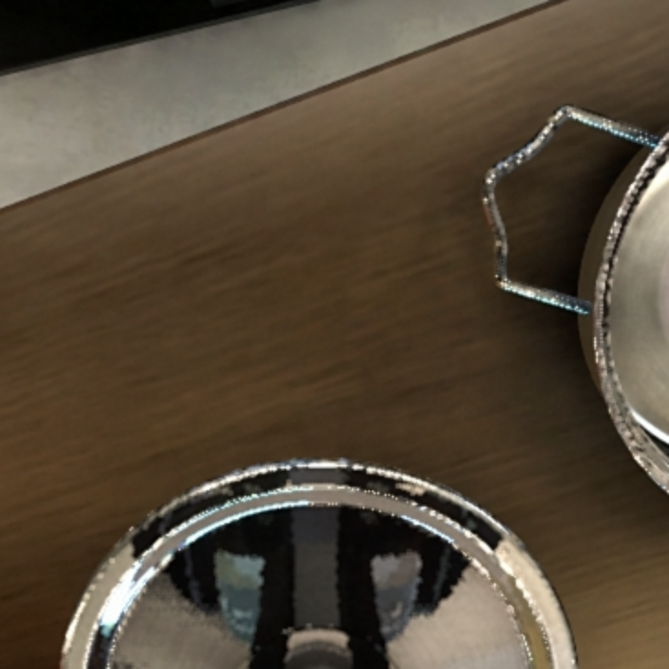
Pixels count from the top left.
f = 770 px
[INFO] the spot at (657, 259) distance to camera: 7 inches
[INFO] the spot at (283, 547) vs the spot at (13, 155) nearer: the spot at (283, 547)
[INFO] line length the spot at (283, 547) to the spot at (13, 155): 33 inches
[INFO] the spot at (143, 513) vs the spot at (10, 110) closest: the spot at (143, 513)
